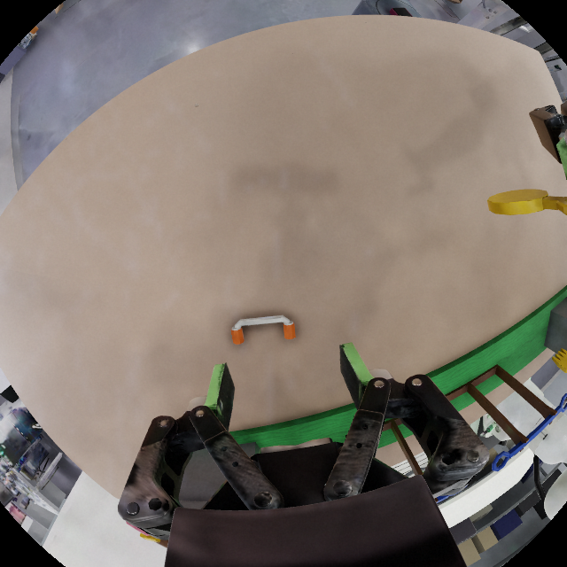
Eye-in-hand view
The range from the camera to the stand at (462, 388) is 24 cm.
Along the camera's viewing axis, the round tag at (511, 198) is 8 cm out.
When the point at (362, 408) and the point at (108, 202) are compared by camera distance, the farther is the point at (108, 202).
Looking at the point at (267, 31) and the point at (481, 220), what sits nearer the lens is the point at (267, 31).
The camera depth at the point at (248, 35) is 14 cm.
The range from the camera to the point at (486, 239) is 20 cm.
The point at (188, 192) lies at roughly 18 cm from the camera.
